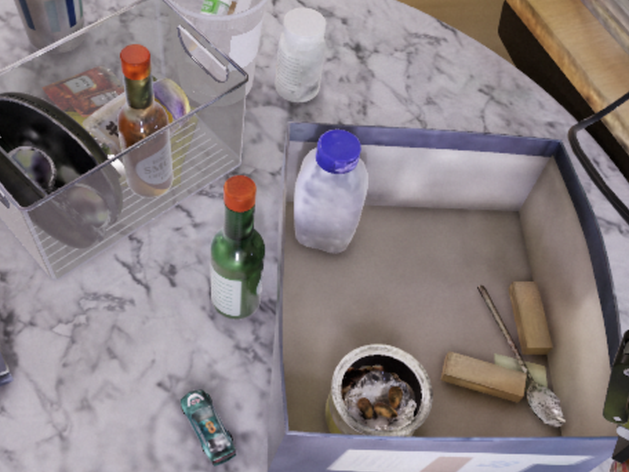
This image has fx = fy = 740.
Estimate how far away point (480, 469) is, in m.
0.633
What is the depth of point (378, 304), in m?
0.745
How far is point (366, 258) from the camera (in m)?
0.771
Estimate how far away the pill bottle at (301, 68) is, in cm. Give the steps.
Actual size ~ 5.1 cm
Opposite edges: (276, 66), (321, 71)
Size in pixels = sqrt((321 - 276)**2 + (71 - 66)**2) = 45 px
Depth = focal length * actual size / size in pixels = 740 * 5.1 / 45 = 83.9 cm
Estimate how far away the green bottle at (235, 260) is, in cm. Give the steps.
Actual size ~ 4.8 cm
Opposite edges: (209, 260), (263, 260)
Size in pixels = 263 - 209 = 54 px
Depth = focal length * actual size / size in pixels = 740 * 4.8 / 54 = 65.8 cm
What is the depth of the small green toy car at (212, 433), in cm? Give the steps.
Actual size ~ 7.2 cm
Opposite edges: (190, 391), (226, 460)
Size in pixels = sqrt((226 - 190)**2 + (460 - 391)**2) = 78 px
Depth = focal length * actual size / size in pixels = 740 * 7.2 / 78 = 68.3 cm
